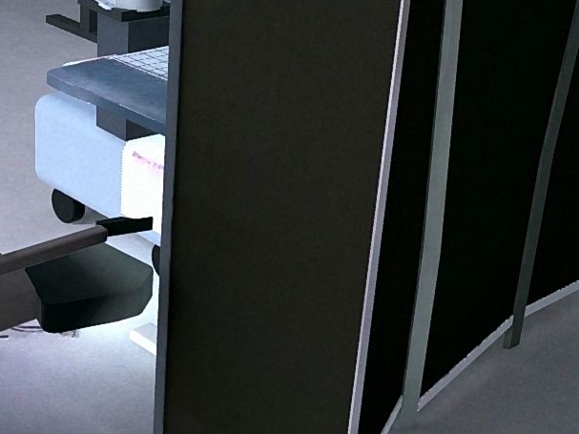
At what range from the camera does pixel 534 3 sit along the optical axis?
101.03 inches

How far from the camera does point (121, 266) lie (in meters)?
2.255

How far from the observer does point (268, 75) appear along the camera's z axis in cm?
205.3

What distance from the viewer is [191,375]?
2.380 m

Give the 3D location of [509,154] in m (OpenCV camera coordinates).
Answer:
(0.516, -0.147, 2.718)

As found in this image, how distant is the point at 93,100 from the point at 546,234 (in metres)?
1.246

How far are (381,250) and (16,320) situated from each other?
66.8 cm

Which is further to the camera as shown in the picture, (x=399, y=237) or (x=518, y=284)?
(x=518, y=284)

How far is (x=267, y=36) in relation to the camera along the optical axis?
6.650 feet

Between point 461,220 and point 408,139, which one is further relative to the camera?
point 461,220

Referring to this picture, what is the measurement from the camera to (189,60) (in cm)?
212.5

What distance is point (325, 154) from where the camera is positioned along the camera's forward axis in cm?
205.0

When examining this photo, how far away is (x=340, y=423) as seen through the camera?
7.376 ft

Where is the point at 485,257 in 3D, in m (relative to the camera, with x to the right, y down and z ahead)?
(0.469, 0.096, 2.788)

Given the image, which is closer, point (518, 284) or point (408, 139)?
point (408, 139)

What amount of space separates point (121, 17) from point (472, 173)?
1039mm

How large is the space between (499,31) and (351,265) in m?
0.711
